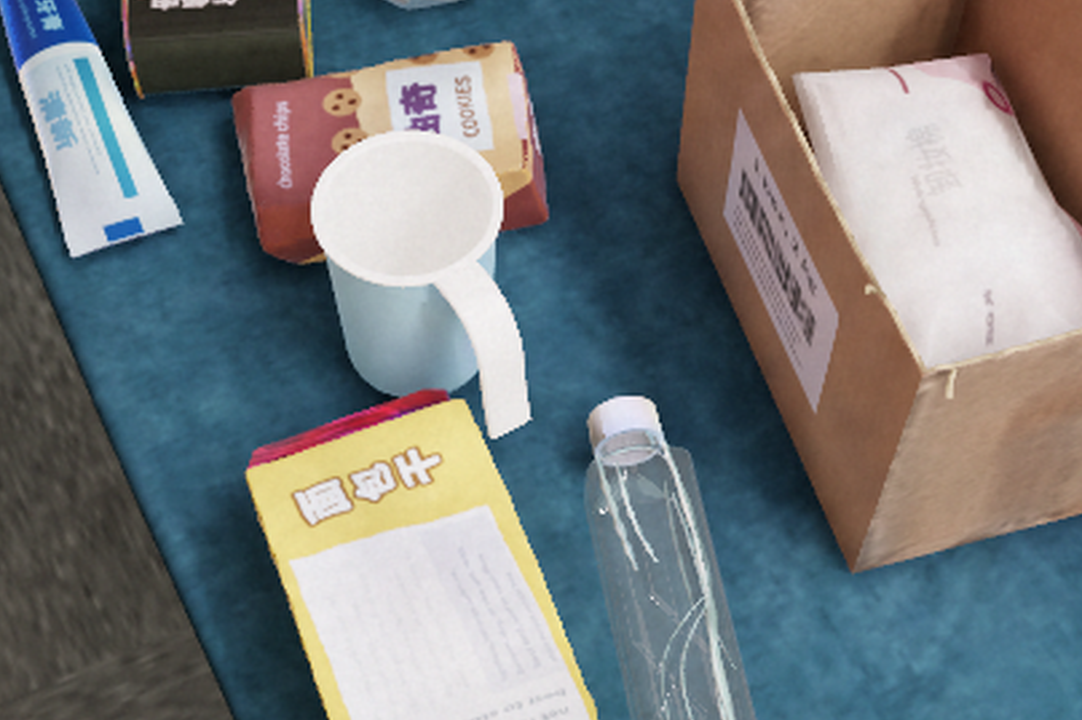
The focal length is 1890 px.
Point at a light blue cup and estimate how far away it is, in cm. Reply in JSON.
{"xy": [376, 212], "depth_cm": 83.5}
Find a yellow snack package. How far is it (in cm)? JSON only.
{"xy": [389, 523], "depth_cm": 76.6}
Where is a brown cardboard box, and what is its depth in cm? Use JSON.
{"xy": [1077, 97], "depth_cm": 77.8}
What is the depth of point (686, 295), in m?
0.88
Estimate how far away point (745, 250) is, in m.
0.84
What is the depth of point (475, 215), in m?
0.82
